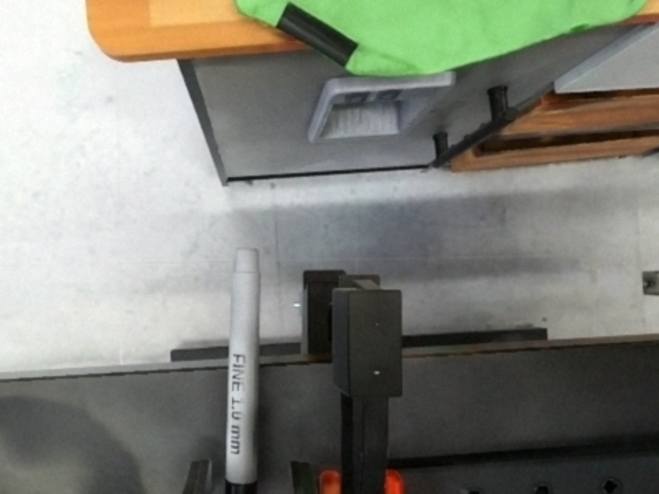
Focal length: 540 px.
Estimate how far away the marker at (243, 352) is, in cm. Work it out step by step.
Actual span ~ 8.8 cm
Edge pixels: (241, 484), (245, 247)
Span in the image = sqrt((245 - 241)**2 + (484 - 247)**2) = 237 px
Depth = focal length * actual span / span in the image = 540 * 8.8 / 237 = 20.1 cm
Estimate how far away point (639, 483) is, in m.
0.201
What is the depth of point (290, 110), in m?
0.537
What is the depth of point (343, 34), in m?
0.336
